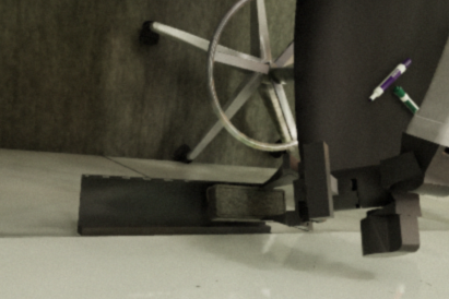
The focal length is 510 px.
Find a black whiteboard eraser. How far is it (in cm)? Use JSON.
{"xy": [238, 205], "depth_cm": 73.9}
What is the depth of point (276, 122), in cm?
174.2
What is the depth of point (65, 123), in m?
1.485
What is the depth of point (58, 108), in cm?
146.5
